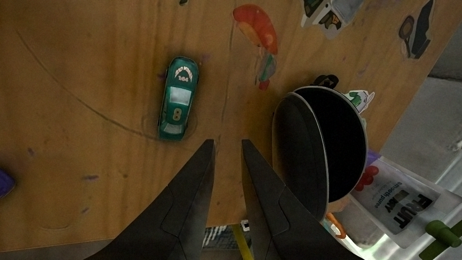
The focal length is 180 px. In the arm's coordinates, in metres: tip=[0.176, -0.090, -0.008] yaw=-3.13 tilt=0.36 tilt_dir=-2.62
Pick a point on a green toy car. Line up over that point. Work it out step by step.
Green toy car: pixel (177, 101)
Where the gripper would land: (199, 98)
Error right in the picture ~ -0.020 m
Error up in the picture ~ 0.006 m
Picture right, in the arm's axes = (cos(yaw), sin(yaw)) = (cos(-3.13), sin(-3.13)) = (-1.000, -0.012)
Picture up, in the arm's axes = (-sin(yaw), cos(yaw)) = (0.012, -1.000)
Move = error right * picture right + error up * picture up = -0.020 * (-1.000, -0.012) + 0.006 * (0.012, -1.000) = (0.020, -0.006) m
Goal = tip + move = (0.176, -0.090) + (0.020, -0.006) = (0.196, -0.096) m
Distance to move = sqrt(0.020**2 + (-0.006)**2) = 0.021 m
Already lined up (within 0.02 m)? 0.021 >= 0.02, so no
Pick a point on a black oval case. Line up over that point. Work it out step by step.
Black oval case: pixel (320, 162)
Where the gripper would land: (199, 98)
Error right in the picture ~ 0.081 m
Error up in the picture ~ -0.038 m
Picture right, in the arm's axes = (cos(yaw), sin(yaw)) = (cos(-3.13), sin(-3.13)) = (-1.000, -0.012)
Picture up, in the arm's axes = (-sin(yaw), cos(yaw)) = (0.012, -1.000)
Move = error right * picture right + error up * picture up = 0.081 * (-1.000, -0.012) + (-0.038) * (0.012, -1.000) = (-0.081, 0.037) m
Goal = tip + move = (0.176, -0.090) + (-0.081, 0.037) = (0.095, -0.053) m
Distance to move = sqrt((-0.081)**2 + 0.037**2) = 0.089 m
Already lined up (within 0.02 m)? 0.089 >= 0.02, so no
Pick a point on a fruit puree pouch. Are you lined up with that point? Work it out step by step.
Fruit puree pouch: pixel (403, 198)
Where the gripper would land: (199, 98)
Error right in the picture ~ 0.221 m
Error up in the picture ~ -0.121 m
Picture right, in the arm's axes = (cos(yaw), sin(yaw)) = (cos(-3.13), sin(-3.13)) = (-1.000, -0.012)
Picture up, in the arm's axes = (-sin(yaw), cos(yaw)) = (0.012, -1.000)
Move = error right * picture right + error up * picture up = 0.221 * (-1.000, -0.012) + (-0.121) * (0.012, -1.000) = (-0.222, 0.118) m
Goal = tip + move = (0.176, -0.090) + (-0.222, 0.118) = (-0.046, 0.028) m
Distance to move = sqrt((-0.222)**2 + 0.118**2) = 0.251 m
Lined up (within 0.02 m)? 0.251 >= 0.02, so no
